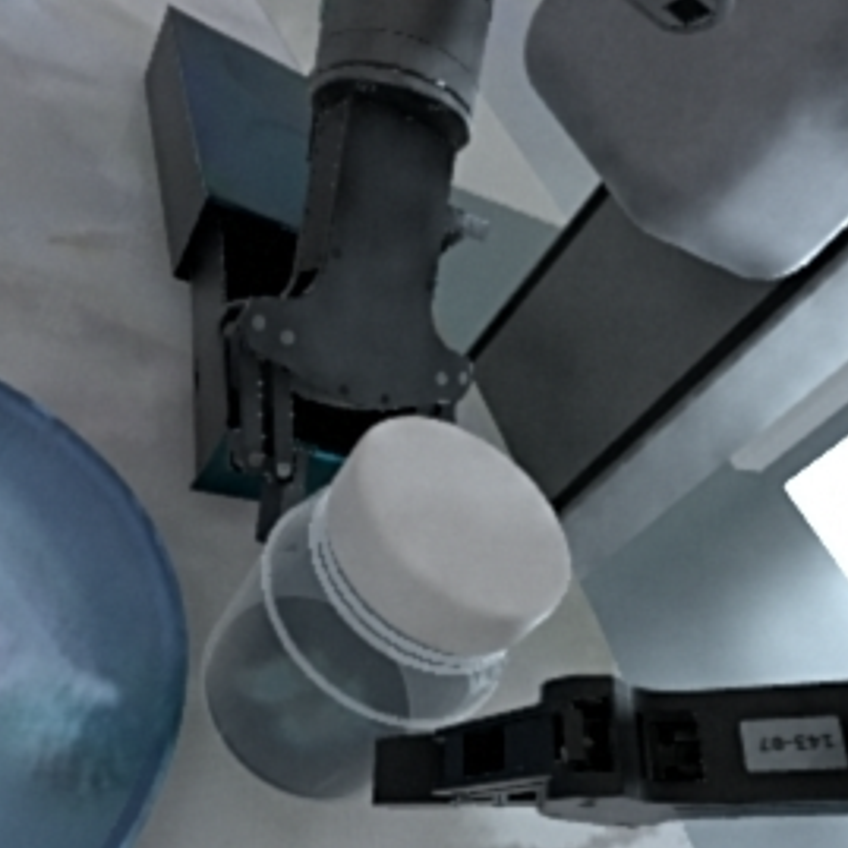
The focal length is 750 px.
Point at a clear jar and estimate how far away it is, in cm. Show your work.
Pixel: (269, 666)
Edge pixels: (239, 586), (407, 734)
Size in the image = √((407 - 239)² + (734 - 586)²) = 224 px
True size ≈ 6.6 cm
Distance from the camera = focal length × true size / size in the image = 750 × 6.6 / 224 = 22.1 cm
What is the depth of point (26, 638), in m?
0.26
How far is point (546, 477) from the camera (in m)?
0.70
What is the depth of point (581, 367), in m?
0.68
